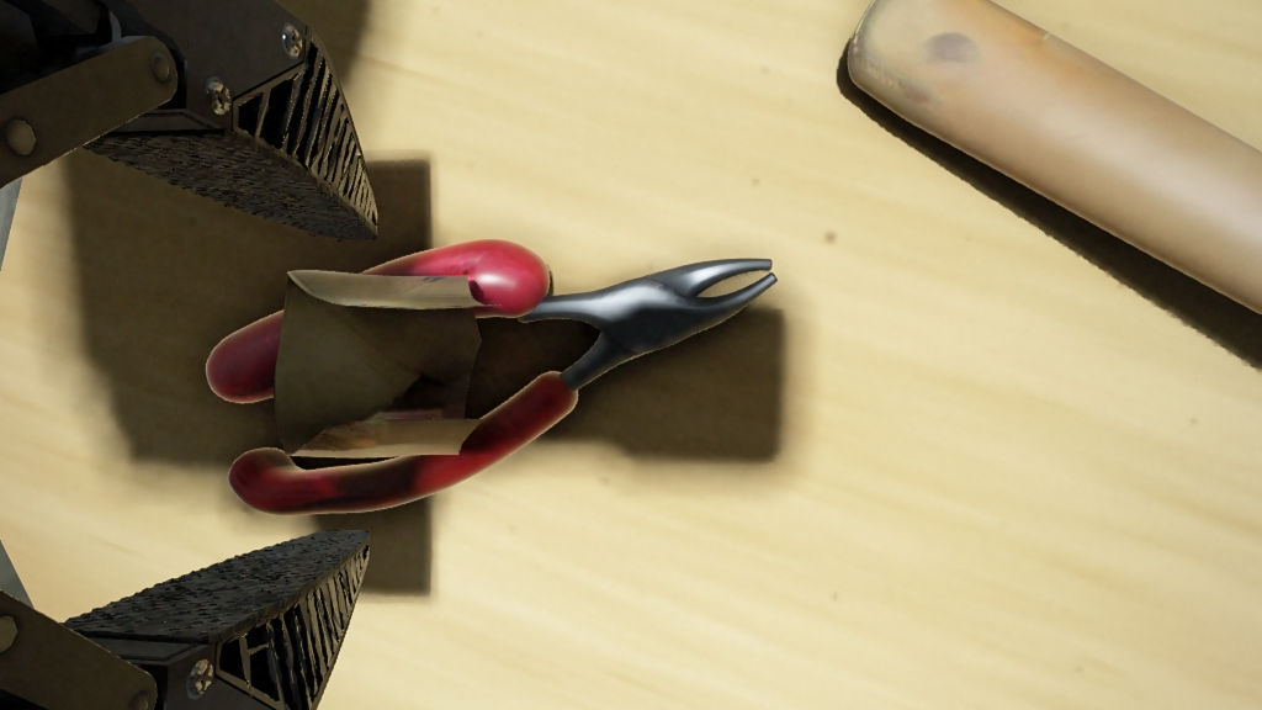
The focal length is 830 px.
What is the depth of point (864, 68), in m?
0.20
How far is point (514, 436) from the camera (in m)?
0.22
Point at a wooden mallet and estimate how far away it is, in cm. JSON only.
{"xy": [1097, 138], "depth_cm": 18.1}
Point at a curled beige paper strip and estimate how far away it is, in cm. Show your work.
Location: (382, 365)
Endpoints: (276, 361), (471, 370)
Size in pixels = sqrt((471 - 276)**2 + (370 - 361)**2) = 195 px
Physical size ~ 5.3 cm
Distance = focal length * physical size / size in pixels = 830 * 5.3 / 195 = 22.6 cm
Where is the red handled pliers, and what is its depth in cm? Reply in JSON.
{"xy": [515, 270], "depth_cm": 21.2}
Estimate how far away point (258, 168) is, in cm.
13.7
